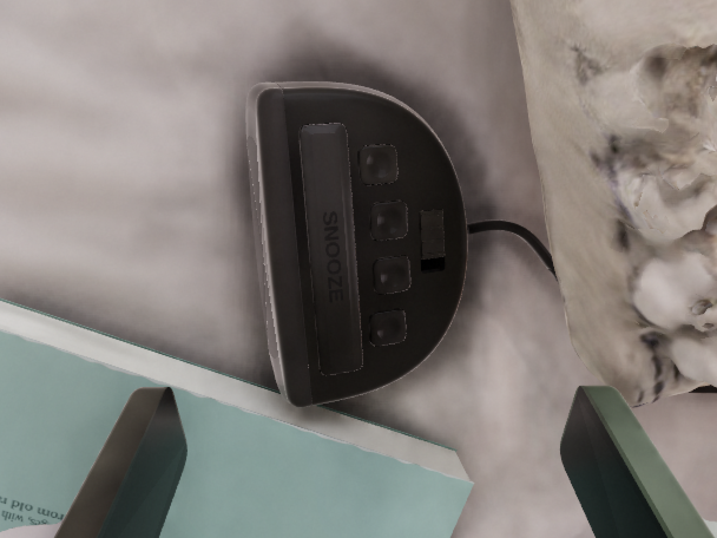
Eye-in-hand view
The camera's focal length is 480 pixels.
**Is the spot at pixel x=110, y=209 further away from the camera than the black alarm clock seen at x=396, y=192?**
yes

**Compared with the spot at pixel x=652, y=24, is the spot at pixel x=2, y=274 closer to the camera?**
no

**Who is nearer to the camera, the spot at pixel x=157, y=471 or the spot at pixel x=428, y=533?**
the spot at pixel x=157, y=471

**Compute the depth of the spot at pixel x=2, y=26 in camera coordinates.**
145 mm

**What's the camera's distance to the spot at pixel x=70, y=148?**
153 mm

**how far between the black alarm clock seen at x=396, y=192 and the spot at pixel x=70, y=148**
106 mm

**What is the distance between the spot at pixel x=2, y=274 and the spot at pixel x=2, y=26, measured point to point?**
77 mm

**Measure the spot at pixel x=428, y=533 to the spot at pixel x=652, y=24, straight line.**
146 mm

